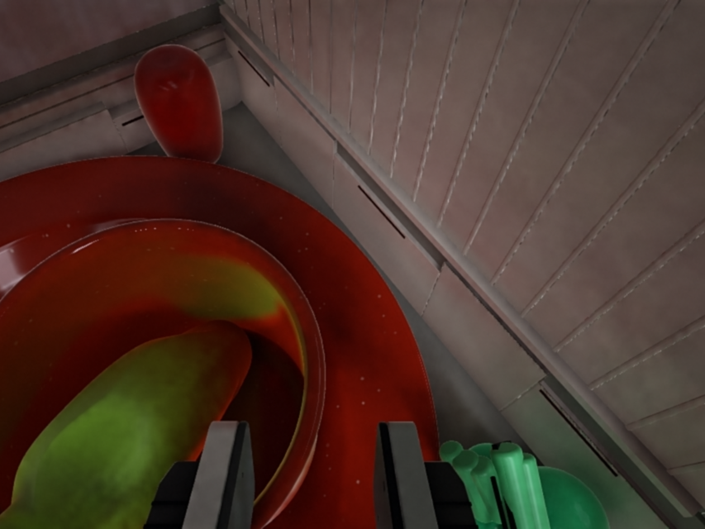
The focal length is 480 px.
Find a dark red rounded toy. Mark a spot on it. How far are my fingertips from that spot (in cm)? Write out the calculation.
Where the fingertips would meet: pixel (313, 453), depth ≈ 9.5 cm
Dark red rounded toy: pixel (186, 108), depth ≈ 21.4 cm
Ahead = object depth − fingertip depth = 21.4 − 9.5 = 11.9 cm
Right of the fingertips ≈ -5.9 cm
Down from the fingertips ≈ -10.7 cm
Distance = √(ahead² + right² + down²) = √(11.9² + (-5.9)² + (-10.7)²) = 17.1 cm
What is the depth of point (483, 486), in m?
0.13
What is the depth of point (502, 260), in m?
0.14
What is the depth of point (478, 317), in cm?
16.9
